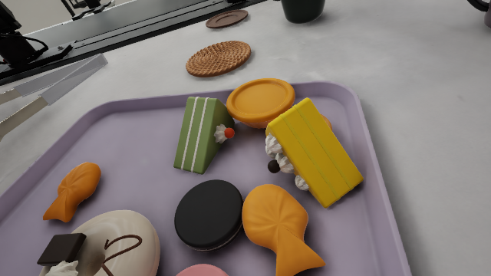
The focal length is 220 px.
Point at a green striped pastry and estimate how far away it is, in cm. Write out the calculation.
Position in the image: (210, 123)
Endpoints: (198, 173), (214, 98)
Apparent size = √((214 - 198)² + (173 - 98)²) = 77 px
Real size ≈ 6.4 cm
Depth = focal length · real size / apparent size = 220 · 6.4 / 77 = 18.3 cm
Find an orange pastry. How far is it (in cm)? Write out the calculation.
Position in the image: (262, 221)
Endpoints: (250, 240), (308, 219)
Apparent size = √((308 - 250)² + (240 - 219)²) = 62 px
Real size ≈ 3.5 cm
Depth = focal length · real size / apparent size = 220 · 3.5 / 62 = 12.4 cm
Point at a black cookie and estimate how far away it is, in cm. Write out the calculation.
Position in the image: (204, 223)
Endpoints: (207, 252), (210, 180)
Apparent size = √((210 - 207)² + (252 - 180)²) = 72 px
Real size ≈ 4.7 cm
Depth = focal length · real size / apparent size = 220 · 4.7 / 72 = 14.4 cm
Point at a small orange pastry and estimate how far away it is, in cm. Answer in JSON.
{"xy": [77, 188], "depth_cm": 18.1}
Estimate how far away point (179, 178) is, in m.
0.183
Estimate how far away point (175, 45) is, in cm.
42.8
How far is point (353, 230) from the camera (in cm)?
12.7
